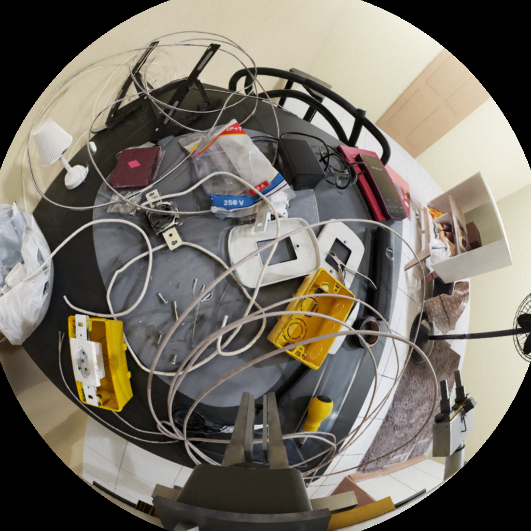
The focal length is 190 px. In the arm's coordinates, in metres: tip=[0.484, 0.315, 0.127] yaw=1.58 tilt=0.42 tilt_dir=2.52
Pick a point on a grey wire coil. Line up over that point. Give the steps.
Grey wire coil: pixel (229, 326)
Spot straight below the gripper: (236, 358)
Error right in the picture: about -0.015 m
Error up in the picture: about 0.045 m
Picture right, in the arm's axes = (cos(yaw), sin(yaw)) = (cos(1.58), sin(1.58)) = (-0.009, 1.000)
Picture up, in the arm's axes = (-sin(yaw), cos(yaw)) = (-1.000, -0.009)
Move = error right * picture right + error up * picture up = -0.015 * (-0.009, 1.000) + 0.045 * (-1.000, -0.009) = (-0.045, -0.015) m
New position = tip + move = (0.484, 0.315) + (-0.045, -0.015) = (0.439, 0.300) m
Length of the move = sqrt((-0.045)^2 + (-0.015)^2) = 0.047 m
Already lined up (within 0.02 m)? 0.047 >= 0.02, so no
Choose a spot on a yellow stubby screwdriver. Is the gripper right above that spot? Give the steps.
Yellow stubby screwdriver: pixel (317, 405)
Spot straight below the gripper: (236, 358)
Error right in the picture: about 0.099 m
Error up in the picture: about -0.071 m
Picture right, in the arm's axes = (cos(yaw), sin(yaw)) = (cos(1.58), sin(1.58)) = (-0.009, 1.000)
Picture up, in the arm's axes = (-sin(yaw), cos(yaw)) = (-1.000, -0.009)
Move = error right * picture right + error up * picture up = 0.099 * (-0.009, 1.000) + (-0.071) * (-1.000, -0.009) = (0.070, 0.100) m
New position = tip + move = (0.484, 0.315) + (0.070, 0.100) = (0.554, 0.415) m
Length of the move = sqrt(0.070^2 + 0.100^2) = 0.122 m
Lined up (within 0.02 m)? 0.122 >= 0.02, so no
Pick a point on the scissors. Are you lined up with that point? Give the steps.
Scissors: pixel (217, 429)
Spot straight below the gripper: (236, 358)
Error right in the picture: about -0.028 m
Error up in the picture: about -0.099 m
Picture right, in the arm's axes = (cos(yaw), sin(yaw)) = (cos(1.58), sin(1.58)) = (-0.009, 1.000)
Picture up, in the arm's axes = (-sin(yaw), cos(yaw)) = (-1.000, -0.009)
Move = error right * picture right + error up * picture up = -0.028 * (-0.009, 1.000) + (-0.099) * (-1.000, -0.009) = (0.099, -0.027) m
New position = tip + move = (0.484, 0.315) + (0.099, -0.027) = (0.583, 0.288) m
Length of the move = sqrt(0.099^2 + (-0.027)^2) = 0.103 m
Lined up (within 0.02 m)? 0.103 >= 0.02, so no
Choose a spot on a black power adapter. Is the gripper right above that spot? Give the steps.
Black power adapter: pixel (295, 153)
Spot straight below the gripper: (236, 358)
Error right in the picture: about 0.076 m
Error up in the picture: about 0.293 m
Picture right, in the arm's axes = (cos(yaw), sin(yaw)) = (cos(1.58), sin(1.58)) = (-0.009, 1.000)
Picture up, in the arm's axes = (-sin(yaw), cos(yaw)) = (-1.000, -0.009)
Move = error right * picture right + error up * picture up = 0.076 * (-0.009, 1.000) + 0.293 * (-1.000, -0.009) = (-0.294, 0.073) m
New position = tip + move = (0.484, 0.315) + (-0.294, 0.073) = (0.190, 0.388) m
Length of the move = sqrt((-0.294)^2 + 0.073^2) = 0.303 m
Lined up (within 0.02 m)? 0.303 >= 0.02, so no
